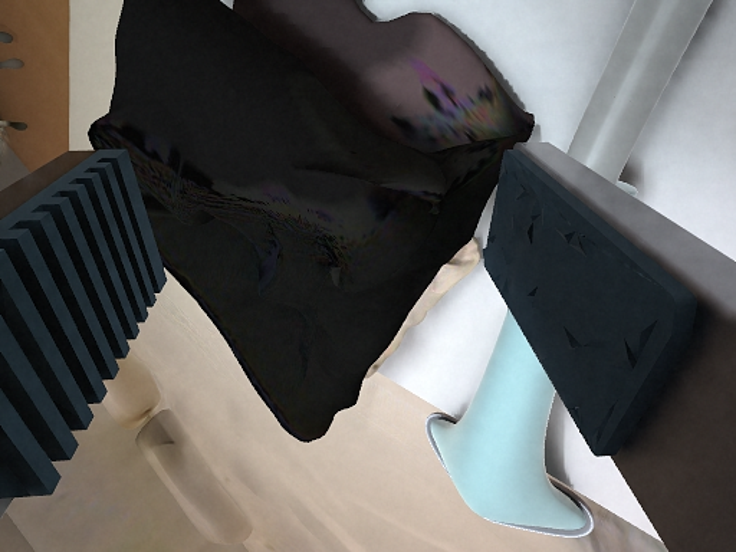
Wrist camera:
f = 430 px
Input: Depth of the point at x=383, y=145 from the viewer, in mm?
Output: Roughly 231 mm.
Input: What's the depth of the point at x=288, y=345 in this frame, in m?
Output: Close to 0.301 m.
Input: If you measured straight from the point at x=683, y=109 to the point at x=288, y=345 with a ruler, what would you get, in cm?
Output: Just about 25.5 cm.
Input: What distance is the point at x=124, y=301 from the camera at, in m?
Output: I'd estimate 0.062 m.
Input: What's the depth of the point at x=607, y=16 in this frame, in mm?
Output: Estimated at 185 mm.
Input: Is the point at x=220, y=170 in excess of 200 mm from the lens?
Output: yes
